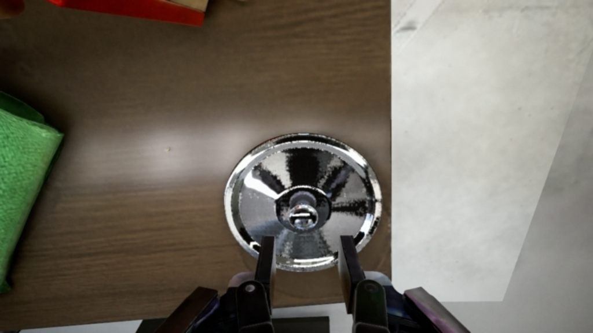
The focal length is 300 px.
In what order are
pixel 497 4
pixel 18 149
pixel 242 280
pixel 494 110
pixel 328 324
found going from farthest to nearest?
pixel 328 324
pixel 494 110
pixel 497 4
pixel 18 149
pixel 242 280

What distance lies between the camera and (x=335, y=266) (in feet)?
0.666

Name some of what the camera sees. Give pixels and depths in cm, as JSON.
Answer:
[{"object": "silver pot lid", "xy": [301, 203], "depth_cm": 18.0}]

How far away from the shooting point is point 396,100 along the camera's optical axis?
33.99 inches

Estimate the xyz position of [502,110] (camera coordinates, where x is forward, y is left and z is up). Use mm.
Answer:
(875, -611, 165)

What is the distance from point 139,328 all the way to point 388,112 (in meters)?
0.496

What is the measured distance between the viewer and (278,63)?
152 millimetres

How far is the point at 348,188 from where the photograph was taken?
0.179m

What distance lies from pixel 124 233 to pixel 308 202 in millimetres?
124

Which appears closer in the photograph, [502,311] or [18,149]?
[18,149]

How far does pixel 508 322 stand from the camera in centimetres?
122.5

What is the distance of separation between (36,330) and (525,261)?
1.981 metres

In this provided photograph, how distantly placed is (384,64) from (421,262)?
3.658 ft

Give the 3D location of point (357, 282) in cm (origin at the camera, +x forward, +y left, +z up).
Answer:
(13.3, -2.8, -5.2)

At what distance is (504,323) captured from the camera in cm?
122.8

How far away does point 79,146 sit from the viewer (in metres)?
0.171

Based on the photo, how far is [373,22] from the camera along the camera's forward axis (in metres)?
0.145

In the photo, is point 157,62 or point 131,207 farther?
point 131,207
